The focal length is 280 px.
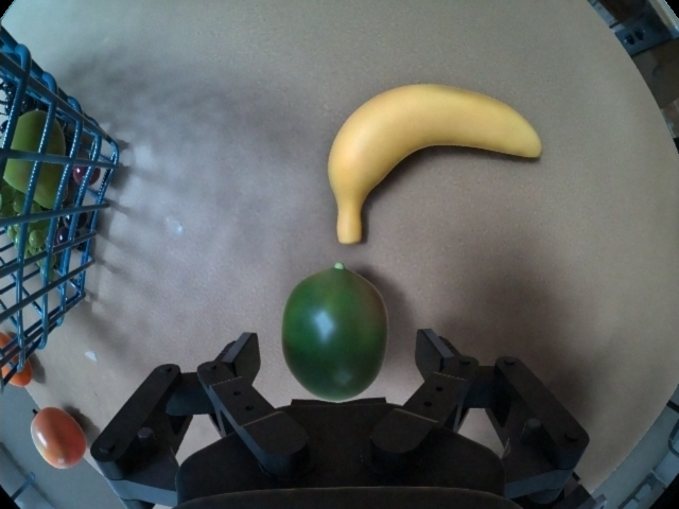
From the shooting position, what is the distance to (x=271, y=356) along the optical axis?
0.189 m

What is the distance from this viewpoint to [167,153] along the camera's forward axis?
6.66 inches

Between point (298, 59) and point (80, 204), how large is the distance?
0.583 feet

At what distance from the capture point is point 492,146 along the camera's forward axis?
0.507 feet

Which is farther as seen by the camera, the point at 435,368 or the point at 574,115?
the point at 574,115

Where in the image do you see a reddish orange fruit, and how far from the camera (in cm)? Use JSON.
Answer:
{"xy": [68, 427], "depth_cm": 17.1}

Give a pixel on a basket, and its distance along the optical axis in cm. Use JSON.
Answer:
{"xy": [57, 102], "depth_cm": 7.4}

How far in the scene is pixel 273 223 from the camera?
0.177 meters

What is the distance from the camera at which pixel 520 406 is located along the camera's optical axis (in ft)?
0.232

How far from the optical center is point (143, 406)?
0.220 ft

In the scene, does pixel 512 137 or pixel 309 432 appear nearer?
pixel 309 432

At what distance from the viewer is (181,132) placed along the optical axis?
168 millimetres

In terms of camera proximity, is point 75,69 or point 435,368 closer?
point 435,368

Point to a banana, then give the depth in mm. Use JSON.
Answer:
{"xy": [383, 136], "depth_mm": 140}

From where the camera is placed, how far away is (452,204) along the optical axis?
0.584 feet

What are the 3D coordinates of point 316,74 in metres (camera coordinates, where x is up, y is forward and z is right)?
(0.121, 0.165, -0.015)

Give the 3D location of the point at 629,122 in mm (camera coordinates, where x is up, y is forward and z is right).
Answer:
(144, 169, 317)

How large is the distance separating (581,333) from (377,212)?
0.232 meters

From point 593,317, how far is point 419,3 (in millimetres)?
320

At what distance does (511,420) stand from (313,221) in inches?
5.93
